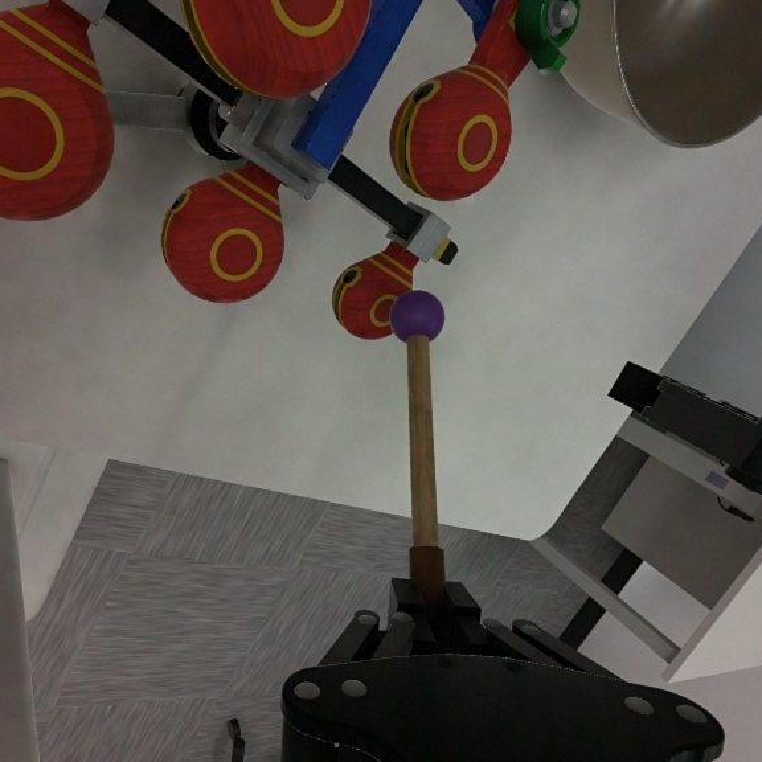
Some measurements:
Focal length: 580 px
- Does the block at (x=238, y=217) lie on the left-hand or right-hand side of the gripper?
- Left.
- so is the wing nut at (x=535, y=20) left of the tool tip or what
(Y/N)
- N.
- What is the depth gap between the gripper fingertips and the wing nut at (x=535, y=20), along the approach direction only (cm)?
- 1.0 cm.
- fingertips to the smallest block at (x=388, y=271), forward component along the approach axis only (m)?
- 0.067 m.
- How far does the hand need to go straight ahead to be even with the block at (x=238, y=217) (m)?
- 0.023 m.
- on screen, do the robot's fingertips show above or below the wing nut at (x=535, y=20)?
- Below.
